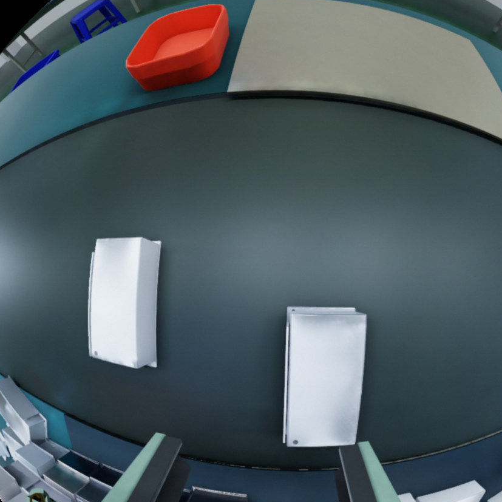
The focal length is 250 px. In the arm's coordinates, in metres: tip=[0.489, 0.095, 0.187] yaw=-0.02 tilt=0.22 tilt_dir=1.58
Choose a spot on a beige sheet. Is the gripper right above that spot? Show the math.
Beige sheet: pixel (366, 65)
Going straight down, the gripper lands at: (273, 381)
Gap right in the picture ≈ 0.101 m
Gap up in the picture ≈ 0.318 m
Picture right, in the arm's axes = (cos(yaw), sin(yaw)) = (cos(-0.02), sin(-0.02)) = (1.000, -0.020)
Picture up, in the arm's axes = (-sin(yaw), cos(yaw)) = (0.020, 1.000)
Move = gap right × picture right + gap up × picture up = 0.101 × (1.000, -0.020) + 0.318 × (0.020, 1.000) = (0.107, 0.316) m
Target = tip + move = (0.489, 0.095) + (0.107, 0.316) = (0.596, 0.411) m
Length of the move = √(0.107² + 0.316²) = 0.334 m
Lined up (within 0.02 m)? 0.334 ≥ 0.02, so no
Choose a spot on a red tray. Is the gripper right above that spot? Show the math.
Red tray: pixel (181, 50)
Going straight down, the gripper lands at: (273, 381)
Gap right in the picture ≈ -0.119 m
Gap up in the picture ≈ 0.365 m
Picture right, in the arm's axes = (cos(yaw), sin(yaw)) = (cos(-0.02), sin(-0.02)) = (1.000, -0.020)
Picture up, in the arm's axes = (-sin(yaw), cos(yaw)) = (0.020, 1.000)
Move = gap right × picture right + gap up × picture up = -0.119 × (1.000, -0.020) + 0.365 × (0.020, 1.000) = (-0.112, 0.367) m
Target = tip + move = (0.489, 0.095) + (-0.112, 0.367) = (0.377, 0.462) m
Length of the move = √((-0.112)² + 0.367²) = 0.384 m
Lined up (within 0.02 m)? 0.384 ≥ 0.02, so no
